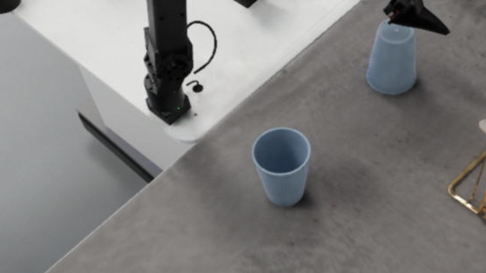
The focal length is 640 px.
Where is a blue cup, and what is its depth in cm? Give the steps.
Position in the image: (392, 73)
Edge pixels: (372, 52), (415, 63)
Apparent size = √((415 − 372)² + (63 − 52)²) = 44 px
Real size ≈ 7.3 cm
Distance = focal length × real size / apparent size = 640 × 7.3 / 44 = 106.2 cm
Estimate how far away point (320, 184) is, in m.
1.00
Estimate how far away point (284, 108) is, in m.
1.10
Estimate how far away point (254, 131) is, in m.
1.08
